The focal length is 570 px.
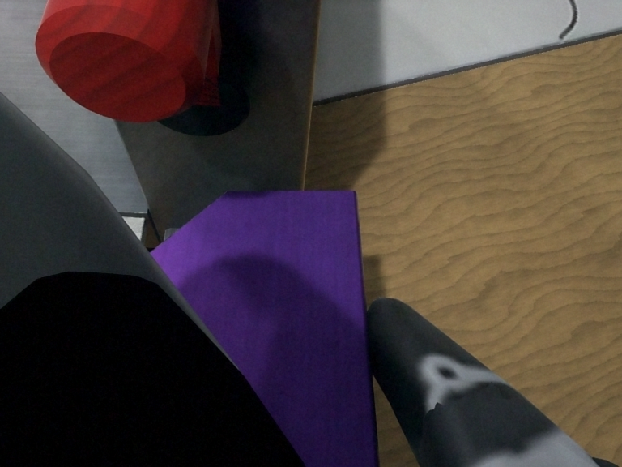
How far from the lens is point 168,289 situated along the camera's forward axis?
0.018 m

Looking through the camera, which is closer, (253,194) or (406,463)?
(253,194)

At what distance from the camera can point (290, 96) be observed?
138 mm

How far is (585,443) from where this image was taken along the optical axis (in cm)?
19.9

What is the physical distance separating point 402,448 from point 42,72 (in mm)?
190

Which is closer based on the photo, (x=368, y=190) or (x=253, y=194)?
(x=253, y=194)

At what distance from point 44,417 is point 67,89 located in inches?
2.20

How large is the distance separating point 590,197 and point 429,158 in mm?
70

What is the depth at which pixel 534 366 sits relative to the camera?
8.25 inches

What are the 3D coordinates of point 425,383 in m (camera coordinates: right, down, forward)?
(0.017, 0.022, 0.084)

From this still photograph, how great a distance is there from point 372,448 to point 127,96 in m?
0.061

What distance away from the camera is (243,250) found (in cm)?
11.1

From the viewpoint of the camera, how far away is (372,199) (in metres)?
0.237

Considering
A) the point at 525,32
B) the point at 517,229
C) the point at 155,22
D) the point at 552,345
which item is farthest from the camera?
the point at 525,32

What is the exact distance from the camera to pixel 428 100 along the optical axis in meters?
0.262

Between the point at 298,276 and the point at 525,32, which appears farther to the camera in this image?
the point at 525,32

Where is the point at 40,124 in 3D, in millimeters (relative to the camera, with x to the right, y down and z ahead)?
(-98, -39, 208)

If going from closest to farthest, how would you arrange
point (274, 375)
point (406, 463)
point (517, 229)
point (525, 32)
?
point (274, 375) < point (406, 463) < point (517, 229) < point (525, 32)

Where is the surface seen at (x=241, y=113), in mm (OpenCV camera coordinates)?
(-15, -26, 126)

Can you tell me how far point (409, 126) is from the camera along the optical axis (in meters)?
0.255

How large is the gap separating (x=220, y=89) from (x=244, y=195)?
0.074 ft

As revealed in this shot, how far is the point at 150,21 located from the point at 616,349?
211mm

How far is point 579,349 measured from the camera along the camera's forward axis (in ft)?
0.701
